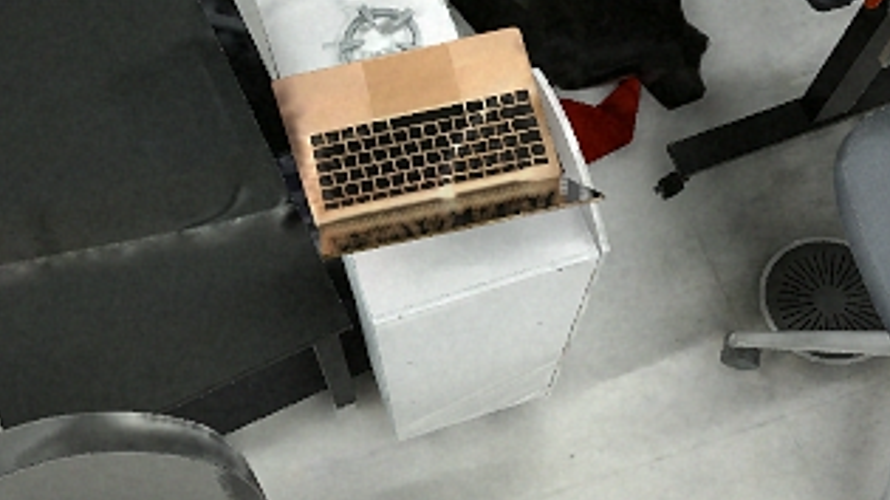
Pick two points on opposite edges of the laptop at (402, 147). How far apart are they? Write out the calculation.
Actual span ≈ 30.8 cm
Edges: (299, 170), (544, 116)
Span in pixels = √((544 − 299)² + (170 − 116)²) = 251 px
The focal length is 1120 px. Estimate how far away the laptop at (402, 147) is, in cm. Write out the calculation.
Distance = focal length × actual span / span in pixels = 1120 × 30.8 / 251 = 137.4 cm
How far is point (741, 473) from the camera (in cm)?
201.8
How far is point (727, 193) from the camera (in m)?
2.215
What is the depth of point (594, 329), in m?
2.142
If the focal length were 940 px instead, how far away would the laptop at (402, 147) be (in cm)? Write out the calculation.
Distance = focal length × actual span / span in pixels = 940 × 30.8 / 251 = 115.3 cm
